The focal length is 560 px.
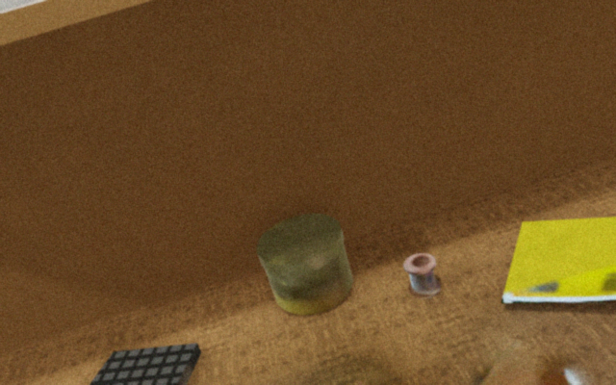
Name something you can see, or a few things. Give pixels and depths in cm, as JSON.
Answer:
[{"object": "flat yellow square", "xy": [560, 265], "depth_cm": 46.6}]

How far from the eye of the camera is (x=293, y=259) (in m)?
0.48

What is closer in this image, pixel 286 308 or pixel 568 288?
pixel 568 288

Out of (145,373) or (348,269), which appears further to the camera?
(348,269)

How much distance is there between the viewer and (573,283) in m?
0.44

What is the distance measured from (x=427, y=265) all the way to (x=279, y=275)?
130 millimetres

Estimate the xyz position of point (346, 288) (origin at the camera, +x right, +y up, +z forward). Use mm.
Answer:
(35, -88, 513)

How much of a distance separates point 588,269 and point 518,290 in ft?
0.19

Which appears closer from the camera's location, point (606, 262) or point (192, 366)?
point (606, 262)

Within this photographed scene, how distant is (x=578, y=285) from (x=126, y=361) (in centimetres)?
38.9

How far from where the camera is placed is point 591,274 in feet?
1.46

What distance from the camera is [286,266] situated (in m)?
0.48

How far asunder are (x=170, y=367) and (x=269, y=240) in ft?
0.46

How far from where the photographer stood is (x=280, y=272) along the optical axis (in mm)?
487

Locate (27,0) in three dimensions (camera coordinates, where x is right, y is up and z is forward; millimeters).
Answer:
(-167, 114, 331)

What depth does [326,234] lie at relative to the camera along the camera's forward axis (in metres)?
0.50

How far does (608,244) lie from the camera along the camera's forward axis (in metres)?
0.47

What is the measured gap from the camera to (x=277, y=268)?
1.592 ft
